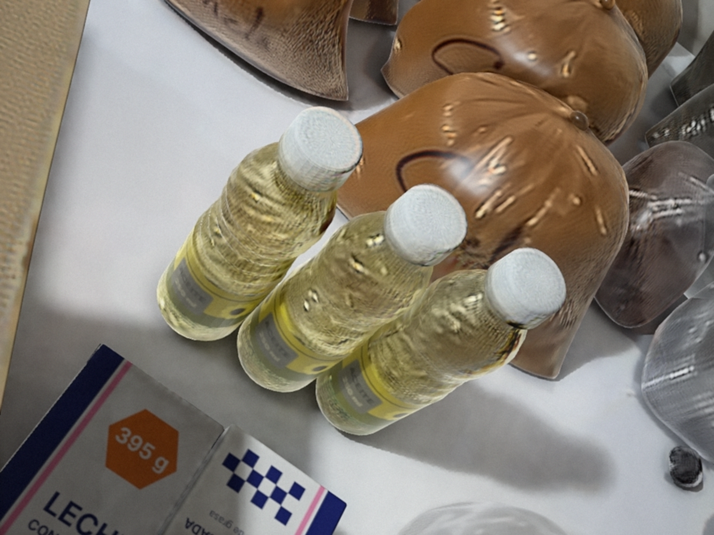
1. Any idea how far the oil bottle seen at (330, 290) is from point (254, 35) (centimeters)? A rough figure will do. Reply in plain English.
Straight line: 20 cm.
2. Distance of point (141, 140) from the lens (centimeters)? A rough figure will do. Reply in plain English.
Its depth is about 48 cm.
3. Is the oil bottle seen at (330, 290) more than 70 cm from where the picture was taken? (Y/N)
N
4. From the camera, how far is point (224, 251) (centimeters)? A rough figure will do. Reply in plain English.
Looks like 37 cm.
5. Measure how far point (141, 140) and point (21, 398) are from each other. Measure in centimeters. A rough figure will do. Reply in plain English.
~16 cm
